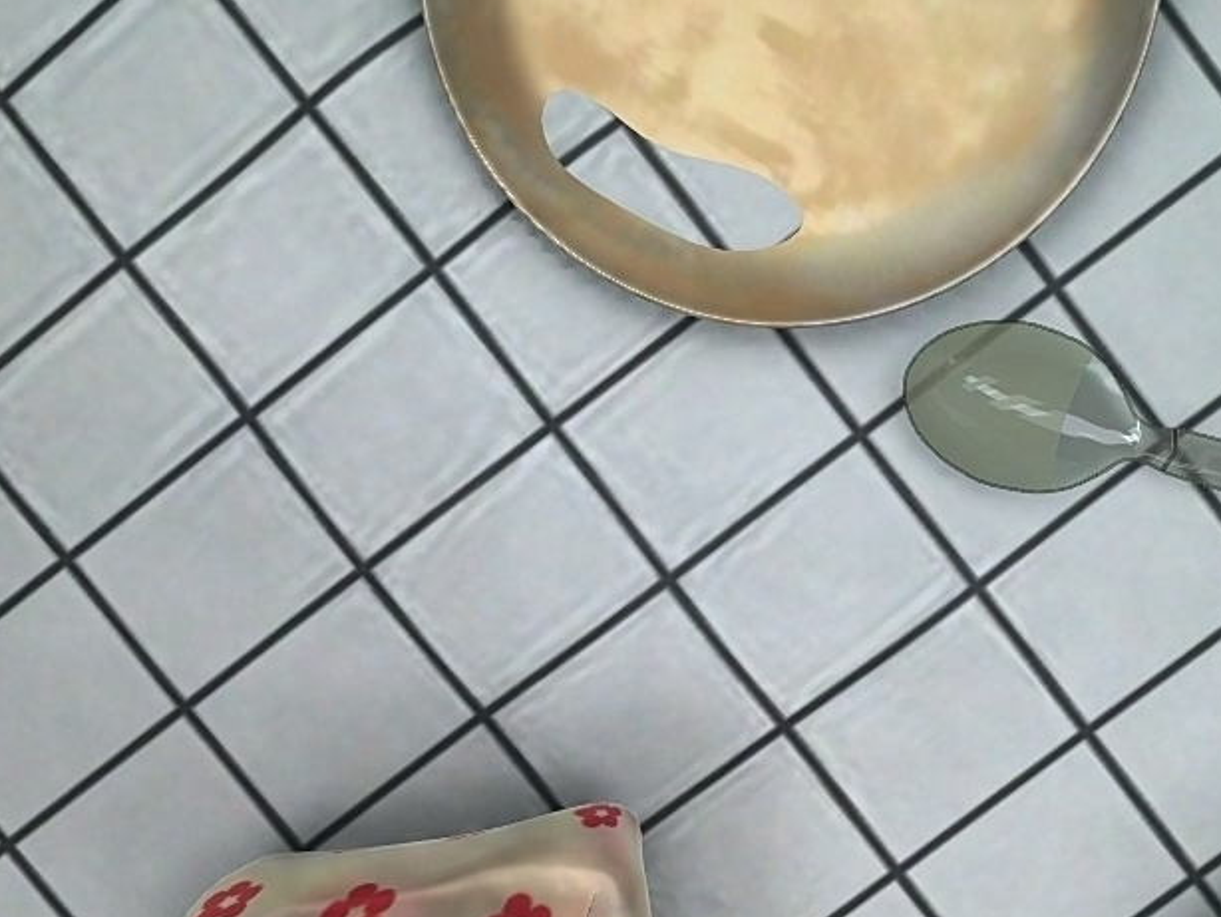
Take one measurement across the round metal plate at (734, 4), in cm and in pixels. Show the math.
Real span ≈ 13.2 cm
Opposite edges: (433, 60), (1144, 60)
Apparent span = 1144 - 433 = 711 px
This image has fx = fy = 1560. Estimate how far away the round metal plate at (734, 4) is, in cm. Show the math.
Distance = focal length × real span / apparent span = 1560 × 13.2 / 711 = 29.0 cm
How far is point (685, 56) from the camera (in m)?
0.29
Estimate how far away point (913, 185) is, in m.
0.30
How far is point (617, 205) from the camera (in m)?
0.30
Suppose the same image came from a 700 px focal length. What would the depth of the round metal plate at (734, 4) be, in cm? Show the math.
Distance = focal length × real span / apparent span = 700 × 13.2 / 711 = 13.0 cm
